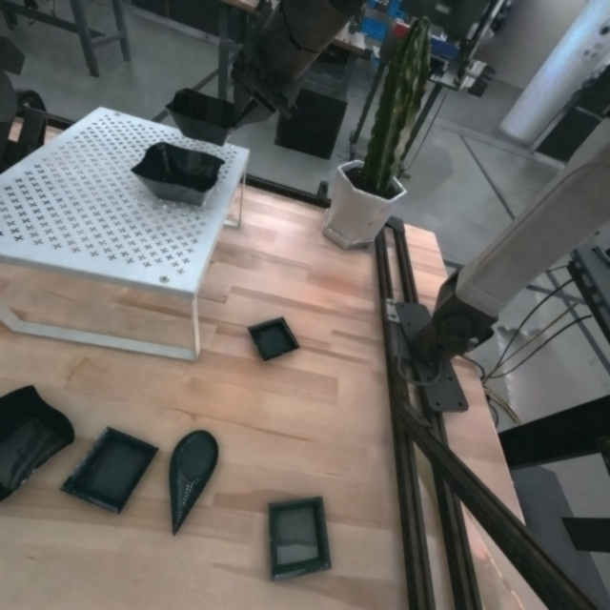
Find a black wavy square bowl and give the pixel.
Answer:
(157,171)

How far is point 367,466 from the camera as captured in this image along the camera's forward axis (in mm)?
366

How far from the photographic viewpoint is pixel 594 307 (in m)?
0.568

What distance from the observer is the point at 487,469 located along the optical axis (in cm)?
40.6

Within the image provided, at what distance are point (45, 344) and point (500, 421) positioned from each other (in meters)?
1.836

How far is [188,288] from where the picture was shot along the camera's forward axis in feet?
0.900

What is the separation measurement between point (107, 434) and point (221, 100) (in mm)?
460

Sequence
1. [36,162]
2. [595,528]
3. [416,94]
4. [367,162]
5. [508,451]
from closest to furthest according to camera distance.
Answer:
[36,162] < [416,94] < [367,162] < [508,451] < [595,528]

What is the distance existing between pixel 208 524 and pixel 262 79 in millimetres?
484

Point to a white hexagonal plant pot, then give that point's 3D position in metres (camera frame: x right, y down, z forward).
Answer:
(353, 193), at (0.089, -0.206, 0.522)

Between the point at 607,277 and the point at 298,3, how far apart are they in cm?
74.1

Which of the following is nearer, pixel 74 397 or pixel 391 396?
pixel 74 397

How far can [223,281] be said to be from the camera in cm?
48.7

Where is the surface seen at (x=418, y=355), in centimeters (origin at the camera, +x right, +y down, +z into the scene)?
(18.2, 8.2, 45.0)

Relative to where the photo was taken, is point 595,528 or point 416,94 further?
point 595,528

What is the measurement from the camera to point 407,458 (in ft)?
1.220

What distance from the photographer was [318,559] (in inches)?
11.54

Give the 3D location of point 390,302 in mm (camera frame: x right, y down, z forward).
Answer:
(159, -4, 524)

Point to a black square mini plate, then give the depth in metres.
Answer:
(109,487), 0.286 metres

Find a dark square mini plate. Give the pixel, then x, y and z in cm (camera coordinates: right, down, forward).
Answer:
[288, 523], at (-1.8, 23.8, 30.6)

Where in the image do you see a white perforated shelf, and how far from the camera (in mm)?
(53, 259), 256 mm

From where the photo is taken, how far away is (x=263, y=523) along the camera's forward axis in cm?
30.4
